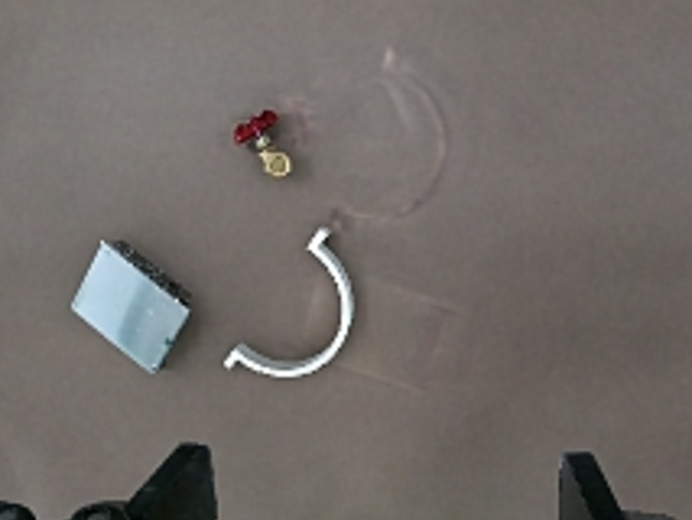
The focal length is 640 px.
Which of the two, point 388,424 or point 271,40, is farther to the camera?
point 388,424

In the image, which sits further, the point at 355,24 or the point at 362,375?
the point at 362,375

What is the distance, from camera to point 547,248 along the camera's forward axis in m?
0.658

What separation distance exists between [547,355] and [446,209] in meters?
0.199

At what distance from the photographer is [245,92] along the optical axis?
2.231 ft

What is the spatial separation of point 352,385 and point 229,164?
0.926 feet

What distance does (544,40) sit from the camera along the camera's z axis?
0.617m

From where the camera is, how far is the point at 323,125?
0.672 metres

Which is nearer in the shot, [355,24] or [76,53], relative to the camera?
[355,24]

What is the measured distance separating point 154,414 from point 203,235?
243mm

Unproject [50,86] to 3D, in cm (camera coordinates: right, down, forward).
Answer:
(-37.5, -20.0, 72.0)

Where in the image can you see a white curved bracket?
[300, 368]

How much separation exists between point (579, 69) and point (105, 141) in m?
0.548

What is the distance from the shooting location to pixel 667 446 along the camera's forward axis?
679 mm

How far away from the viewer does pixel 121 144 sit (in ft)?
2.349

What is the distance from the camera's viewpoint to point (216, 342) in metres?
0.740

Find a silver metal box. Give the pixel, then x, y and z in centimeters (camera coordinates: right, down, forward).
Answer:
[118,297], at (-26.3, 4.7, 70.7)

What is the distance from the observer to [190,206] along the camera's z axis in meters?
0.715

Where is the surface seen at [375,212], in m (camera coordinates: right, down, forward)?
(0.031, -0.050, 0.681)
